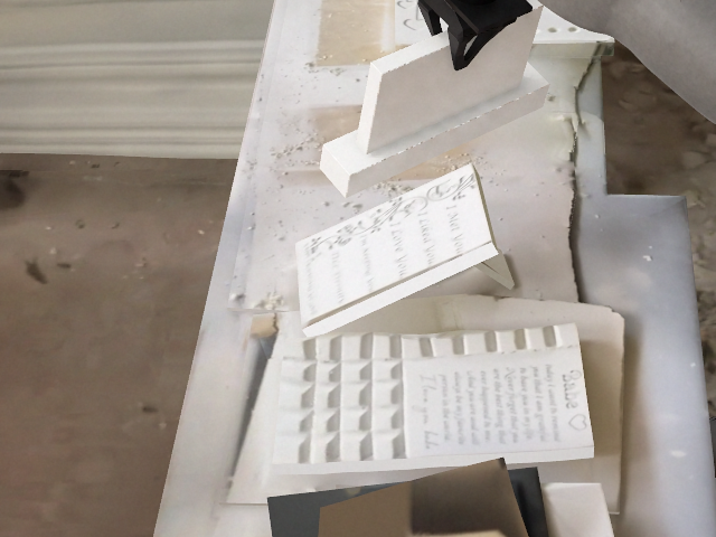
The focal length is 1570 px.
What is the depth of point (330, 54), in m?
1.817
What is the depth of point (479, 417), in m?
1.364
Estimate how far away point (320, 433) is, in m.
1.369
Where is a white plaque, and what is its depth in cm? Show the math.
Position in the image: (436, 119)
Endpoints: (323, 146), (530, 51)
Size in the image = sqrt((530 - 323)^2 + (146 - 51)^2) = 228 px
Real size ≈ 23.5 cm
Depth = focal length * real size / size in the image = 1570 * 23.5 / 228 = 161.8 cm
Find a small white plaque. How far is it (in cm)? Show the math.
Position in the image: (328, 261)
Endpoints: (298, 288), (491, 226)
Size in the image = sqrt((491 - 298)^2 + (288 - 226)^2) = 203 px
Real size ≈ 19.6 cm
Depth = focal length * real size / size in the image = 1570 * 19.6 / 203 = 151.6 cm
